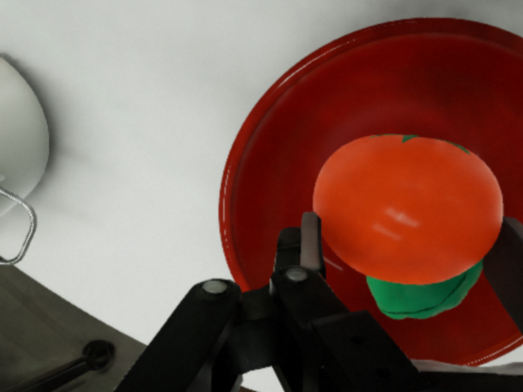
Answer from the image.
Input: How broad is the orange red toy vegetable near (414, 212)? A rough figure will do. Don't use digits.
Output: five centimetres
